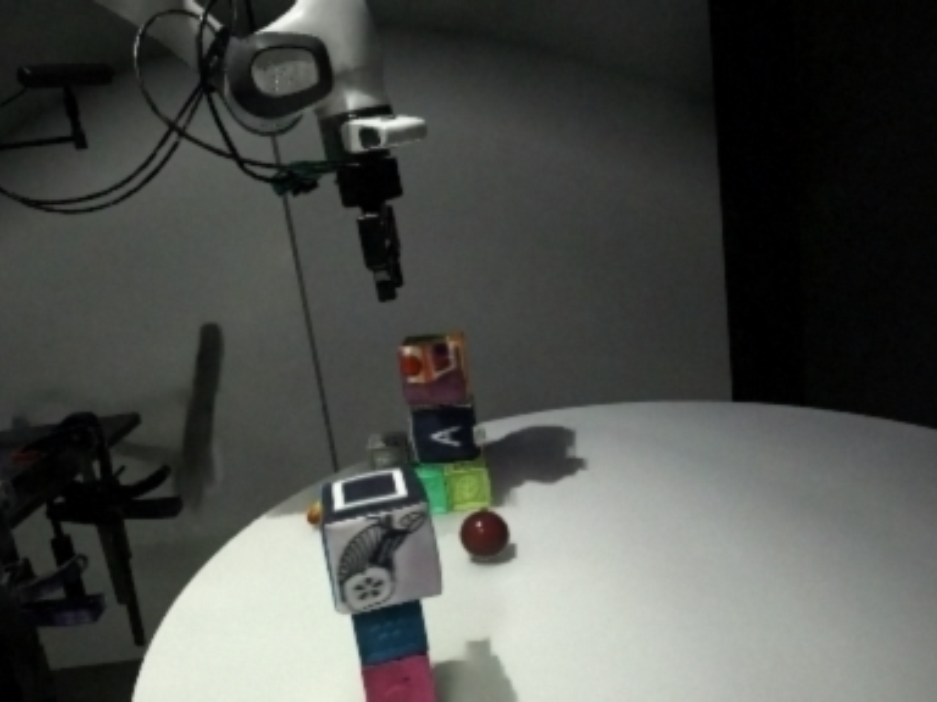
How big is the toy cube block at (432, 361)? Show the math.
Physical span ≈ 9.0 cm
Opposite edges: (429, 334), (438, 404)
Span in pixels = √((438 - 429)² + (404 - 334)²) = 71 px
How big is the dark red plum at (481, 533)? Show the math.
Physical span ≈ 5.4 cm
Opposite edges: (459, 533), (509, 533)
Span in pixels = 509 - 459 = 50 px
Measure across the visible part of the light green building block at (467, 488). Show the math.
Physical span ≈ 5.8 cm
Opposite edges: (464, 463), (471, 509)
Span in pixels = √((471 - 464)² + (509 - 463)²) = 47 px
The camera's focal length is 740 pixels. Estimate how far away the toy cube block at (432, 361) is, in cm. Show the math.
Distance from the camera = focal length × physical span / span in pixels = 740 × 9.0 / 71 = 93.8 cm
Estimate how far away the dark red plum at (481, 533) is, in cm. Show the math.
Distance from the camera = focal length × physical span / span in pixels = 740 × 5.4 / 50 = 79.9 cm
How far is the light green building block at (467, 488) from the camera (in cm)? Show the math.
Distance from the camera = focal length × physical span / span in pixels = 740 × 5.8 / 47 = 91.3 cm
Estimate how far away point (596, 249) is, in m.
1.718
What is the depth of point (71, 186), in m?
1.713
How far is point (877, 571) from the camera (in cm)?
68.8
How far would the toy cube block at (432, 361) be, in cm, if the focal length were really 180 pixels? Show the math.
Distance from the camera = focal length × physical span / span in pixels = 180 × 9.0 / 71 = 22.8 cm
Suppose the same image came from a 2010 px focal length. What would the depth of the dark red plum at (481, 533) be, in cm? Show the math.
Distance from the camera = focal length × physical span / span in pixels = 2010 × 5.4 / 50 = 217.1 cm
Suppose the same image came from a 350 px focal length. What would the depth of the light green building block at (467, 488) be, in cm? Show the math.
Distance from the camera = focal length × physical span / span in pixels = 350 × 5.8 / 47 = 43.2 cm
